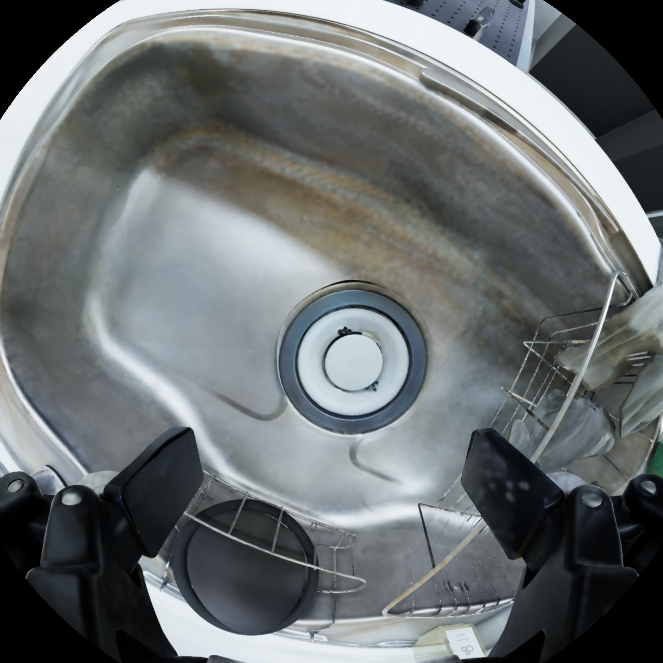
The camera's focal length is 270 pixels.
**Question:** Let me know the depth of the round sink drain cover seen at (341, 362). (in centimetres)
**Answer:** 34.2 cm

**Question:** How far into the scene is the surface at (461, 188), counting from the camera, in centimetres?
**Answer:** 16.9 cm

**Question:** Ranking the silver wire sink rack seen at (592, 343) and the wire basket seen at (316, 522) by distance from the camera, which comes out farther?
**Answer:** The wire basket

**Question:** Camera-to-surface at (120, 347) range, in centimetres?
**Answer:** 30.6 cm

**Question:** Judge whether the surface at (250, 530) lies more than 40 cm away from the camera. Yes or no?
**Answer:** No

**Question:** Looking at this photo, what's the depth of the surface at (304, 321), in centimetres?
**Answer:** 32.3 cm

